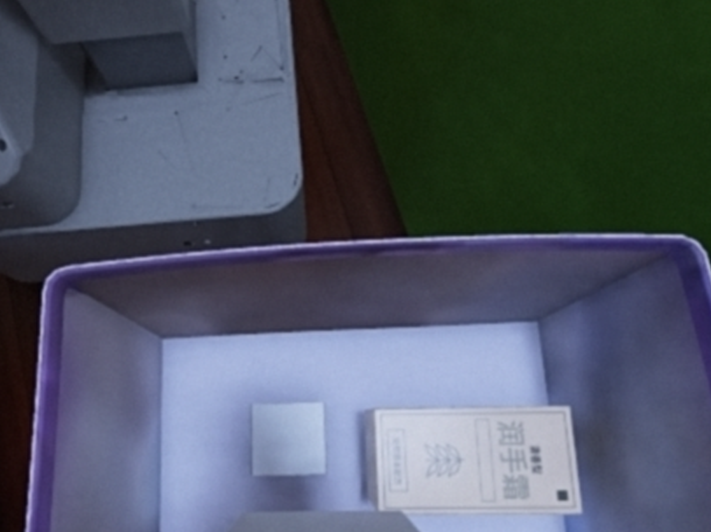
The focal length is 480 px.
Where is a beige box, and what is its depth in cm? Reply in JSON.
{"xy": [494, 438], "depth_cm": 23.0}
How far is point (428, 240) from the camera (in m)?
0.17
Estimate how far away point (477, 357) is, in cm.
28.6
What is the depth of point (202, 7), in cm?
63.5
